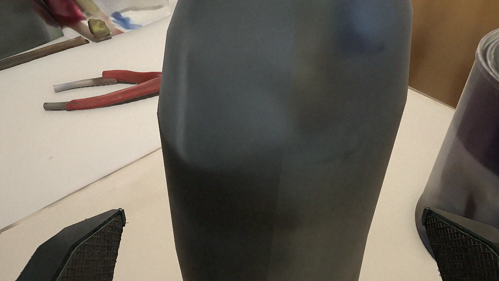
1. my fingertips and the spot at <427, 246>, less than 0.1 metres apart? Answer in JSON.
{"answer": false}
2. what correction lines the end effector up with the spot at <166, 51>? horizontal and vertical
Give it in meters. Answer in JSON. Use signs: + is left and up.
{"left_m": 0.03, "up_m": 0.04}
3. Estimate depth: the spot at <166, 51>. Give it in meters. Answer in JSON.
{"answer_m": 0.10}
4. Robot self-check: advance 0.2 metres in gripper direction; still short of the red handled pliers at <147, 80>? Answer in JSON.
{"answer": true}
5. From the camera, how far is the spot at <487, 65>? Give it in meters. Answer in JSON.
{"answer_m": 0.20}
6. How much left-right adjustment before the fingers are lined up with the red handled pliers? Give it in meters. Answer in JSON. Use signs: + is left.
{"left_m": 0.12}
